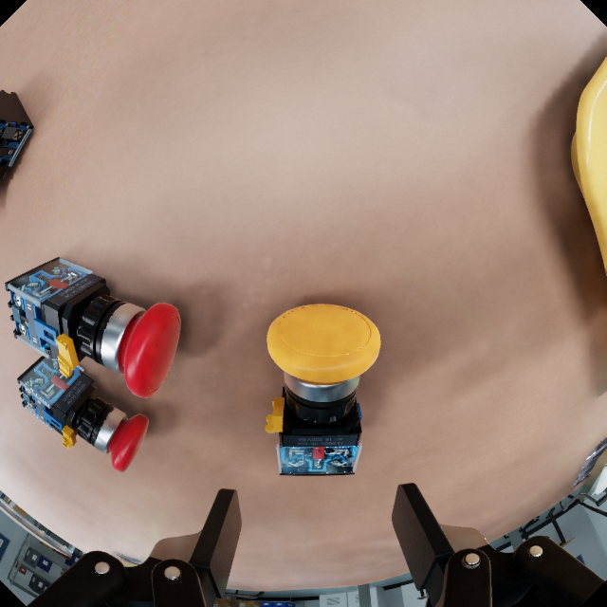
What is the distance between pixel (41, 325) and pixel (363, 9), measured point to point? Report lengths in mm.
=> 173 mm
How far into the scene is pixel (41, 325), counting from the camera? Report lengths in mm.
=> 76 mm
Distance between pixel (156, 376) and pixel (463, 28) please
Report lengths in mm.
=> 186 mm
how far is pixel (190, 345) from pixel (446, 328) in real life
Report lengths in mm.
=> 118 mm
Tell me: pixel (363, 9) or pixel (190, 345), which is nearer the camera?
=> Pixel (363, 9)
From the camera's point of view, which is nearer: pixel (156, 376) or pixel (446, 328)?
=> Pixel (156, 376)
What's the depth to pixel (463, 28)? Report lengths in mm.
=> 62 mm
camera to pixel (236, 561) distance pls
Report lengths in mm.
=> 283 mm
